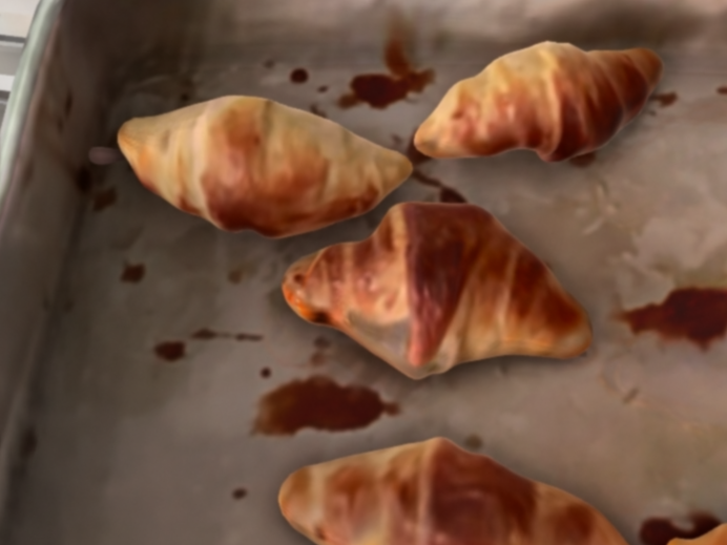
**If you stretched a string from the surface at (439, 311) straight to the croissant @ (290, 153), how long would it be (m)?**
approx. 0.063m

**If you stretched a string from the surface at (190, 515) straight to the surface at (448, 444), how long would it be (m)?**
approx. 0.079m

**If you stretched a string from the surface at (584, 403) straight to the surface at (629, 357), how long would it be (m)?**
approx. 0.020m

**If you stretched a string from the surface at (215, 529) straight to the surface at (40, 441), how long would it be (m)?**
approx. 0.063m

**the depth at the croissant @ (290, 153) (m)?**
approx. 0.255m

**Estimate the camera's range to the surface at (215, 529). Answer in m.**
approx. 0.253m

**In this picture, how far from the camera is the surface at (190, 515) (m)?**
approx. 0.256m

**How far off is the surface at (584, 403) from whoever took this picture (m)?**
approx. 0.258m

